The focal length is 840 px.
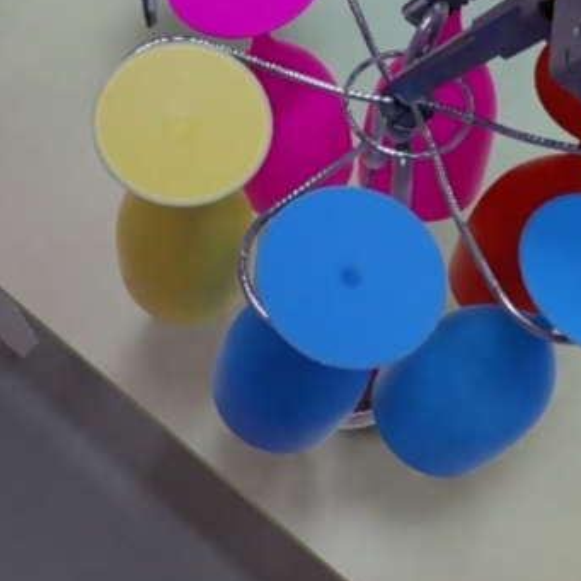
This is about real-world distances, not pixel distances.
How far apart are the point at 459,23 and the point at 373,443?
311 millimetres

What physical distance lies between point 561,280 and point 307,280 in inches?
4.04

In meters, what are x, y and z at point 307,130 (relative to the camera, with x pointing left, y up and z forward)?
(-0.009, 0.087, 0.473)

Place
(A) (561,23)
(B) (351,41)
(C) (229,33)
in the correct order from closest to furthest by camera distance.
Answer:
(A) (561,23) → (C) (229,33) → (B) (351,41)

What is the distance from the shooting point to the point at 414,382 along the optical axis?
43.3cm

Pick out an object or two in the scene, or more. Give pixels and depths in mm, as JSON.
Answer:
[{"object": "blue wine glass", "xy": [365, 288], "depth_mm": 327}, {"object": "silver metal wine glass rack", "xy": [373, 154], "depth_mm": 474}, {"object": "yellow wine glass", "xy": [152, 106], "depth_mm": 359}]

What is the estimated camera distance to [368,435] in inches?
25.08

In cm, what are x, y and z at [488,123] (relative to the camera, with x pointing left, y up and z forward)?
(-8.5, 7.1, 37.7)

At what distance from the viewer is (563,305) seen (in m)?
0.337

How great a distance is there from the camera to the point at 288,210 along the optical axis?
1.085ft

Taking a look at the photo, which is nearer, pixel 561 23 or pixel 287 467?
pixel 561 23

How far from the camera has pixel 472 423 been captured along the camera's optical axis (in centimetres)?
41.6

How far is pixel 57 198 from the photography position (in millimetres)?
708

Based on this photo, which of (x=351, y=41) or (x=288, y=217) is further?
(x=351, y=41)

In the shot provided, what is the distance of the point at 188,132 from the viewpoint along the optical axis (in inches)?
14.16

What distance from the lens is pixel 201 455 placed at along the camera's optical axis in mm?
624

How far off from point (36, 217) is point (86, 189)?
47 millimetres

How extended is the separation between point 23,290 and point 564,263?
0.461 meters
